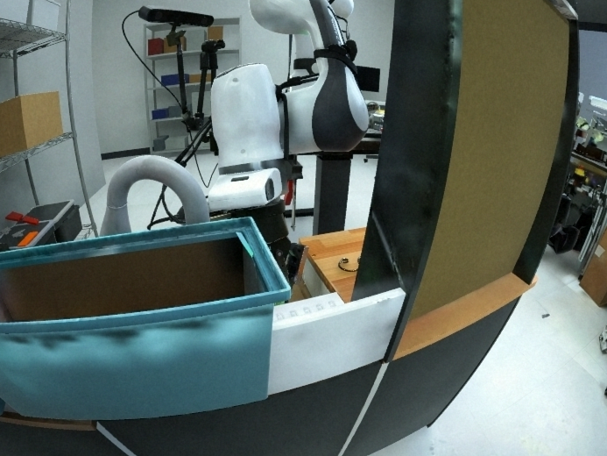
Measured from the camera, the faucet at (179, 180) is 8 in away.
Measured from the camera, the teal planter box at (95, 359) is 5 in away.
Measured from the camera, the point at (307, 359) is 9 in away.
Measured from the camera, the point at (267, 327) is 6 in away.
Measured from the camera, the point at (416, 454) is 24 in away.
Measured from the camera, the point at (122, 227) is 9 in away.
